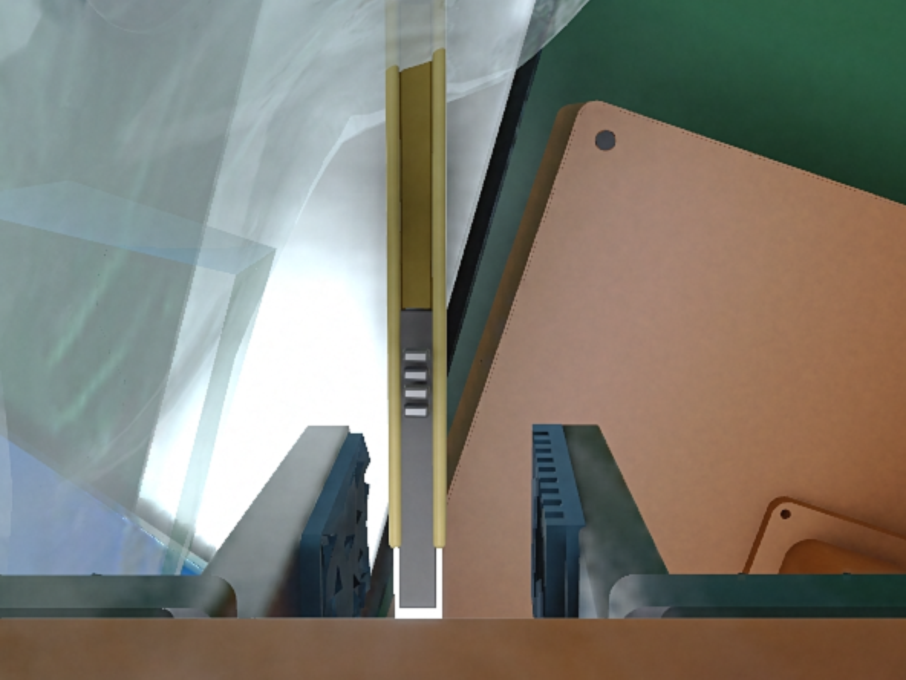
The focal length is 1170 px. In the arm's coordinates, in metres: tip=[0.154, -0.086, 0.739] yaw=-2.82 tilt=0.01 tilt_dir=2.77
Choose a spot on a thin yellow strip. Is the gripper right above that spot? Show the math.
Thin yellow strip: at (421, 536)
Going straight down, the gripper lands at: (478, 181)
Error right in the picture ≈ -0.007 m
Error up in the picture ≈ -0.024 m
Picture right, in the arm's axes = (cos(yaw), sin(yaw)) = (cos(-2.82), sin(-2.82)) = (-0.949, -0.316)
Picture up, in the arm's axes = (-sin(yaw), cos(yaw)) = (0.316, -0.949)
Move = error right × picture right + error up × picture up = -0.007 × (-0.949, -0.316) + (-0.024) × (0.316, -0.949) = (-0.001, 0.025) m
Goal = tip + move = (0.154, -0.086) + (-0.001, 0.025) = (0.153, -0.061) m
Length of the move = √((-0.001)² + 0.025²) = 0.025 m
Lined up (within 0.02 m)? 0.025 ≥ 0.02, so no
